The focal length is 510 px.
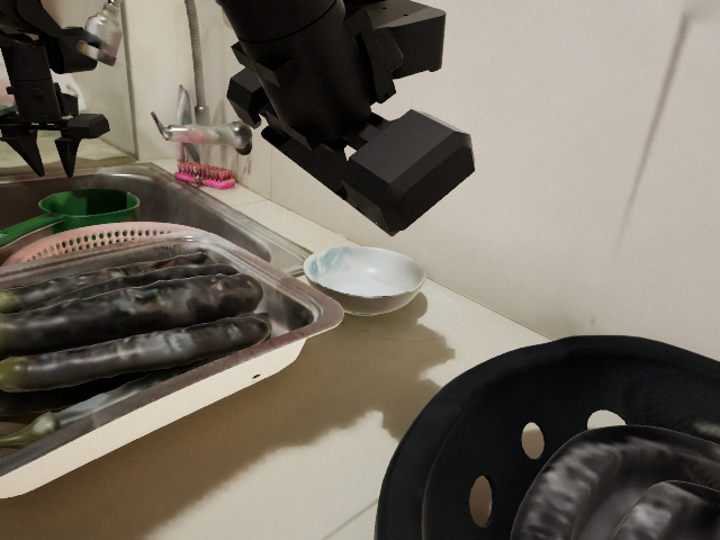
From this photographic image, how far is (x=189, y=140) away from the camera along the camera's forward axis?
84.4 centimetres

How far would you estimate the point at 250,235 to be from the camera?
75.9 cm

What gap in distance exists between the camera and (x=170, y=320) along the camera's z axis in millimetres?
402

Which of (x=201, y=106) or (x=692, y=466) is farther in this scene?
(x=201, y=106)

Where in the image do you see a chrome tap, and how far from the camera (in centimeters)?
(236, 134), 88.7 centimeters

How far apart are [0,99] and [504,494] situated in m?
1.292

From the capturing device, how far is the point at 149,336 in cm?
38.1

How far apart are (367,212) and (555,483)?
17.1 centimetres

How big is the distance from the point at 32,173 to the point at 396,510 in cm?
95.5

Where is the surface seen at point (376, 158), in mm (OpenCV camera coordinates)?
(8, -56, 258)

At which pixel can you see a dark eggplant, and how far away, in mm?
[146,345], 372 mm

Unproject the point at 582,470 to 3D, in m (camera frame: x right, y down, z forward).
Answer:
(0.118, 0.107, 0.273)

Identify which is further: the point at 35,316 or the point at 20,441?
the point at 35,316

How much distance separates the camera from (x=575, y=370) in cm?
33.3

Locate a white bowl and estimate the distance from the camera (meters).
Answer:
(326, 272), 0.601 meters

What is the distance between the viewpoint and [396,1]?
0.317 meters

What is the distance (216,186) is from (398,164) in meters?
0.734

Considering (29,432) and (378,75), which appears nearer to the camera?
(378,75)

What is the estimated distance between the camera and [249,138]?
90.2 centimetres

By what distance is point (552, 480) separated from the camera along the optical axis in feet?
0.874
